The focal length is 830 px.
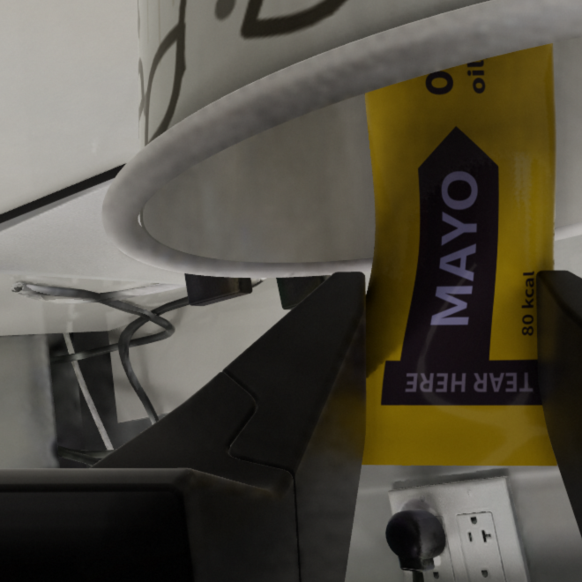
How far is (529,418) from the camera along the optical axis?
0.347ft

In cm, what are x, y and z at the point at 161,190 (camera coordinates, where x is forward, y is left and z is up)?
(10.0, 1.5, 1.2)

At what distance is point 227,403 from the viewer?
71mm

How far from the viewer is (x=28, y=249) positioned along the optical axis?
52.1 centimetres

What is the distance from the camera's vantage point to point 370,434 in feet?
0.357

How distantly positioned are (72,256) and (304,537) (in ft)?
1.682

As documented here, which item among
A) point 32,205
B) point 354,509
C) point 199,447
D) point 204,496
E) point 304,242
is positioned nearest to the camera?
point 204,496

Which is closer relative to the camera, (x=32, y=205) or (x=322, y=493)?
(x=322, y=493)

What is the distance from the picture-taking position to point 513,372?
106 mm

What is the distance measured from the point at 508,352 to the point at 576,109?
0.152 ft

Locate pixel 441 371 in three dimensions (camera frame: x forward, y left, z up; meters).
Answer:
(0.107, -0.019, -0.010)

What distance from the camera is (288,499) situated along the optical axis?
6.0cm

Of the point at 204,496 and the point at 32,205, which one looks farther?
the point at 32,205

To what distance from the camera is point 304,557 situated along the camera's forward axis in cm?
6.7

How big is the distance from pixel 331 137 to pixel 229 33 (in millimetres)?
66

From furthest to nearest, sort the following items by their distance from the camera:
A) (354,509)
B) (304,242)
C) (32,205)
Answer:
(32,205) > (304,242) > (354,509)

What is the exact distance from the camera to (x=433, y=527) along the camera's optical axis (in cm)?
65.5

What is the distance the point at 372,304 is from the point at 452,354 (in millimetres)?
12

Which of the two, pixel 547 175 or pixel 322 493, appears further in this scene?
pixel 547 175

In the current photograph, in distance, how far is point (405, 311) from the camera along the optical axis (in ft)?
0.350

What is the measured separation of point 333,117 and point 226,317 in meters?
0.697

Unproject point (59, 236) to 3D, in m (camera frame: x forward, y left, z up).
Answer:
(0.503, 0.137, 0.033)
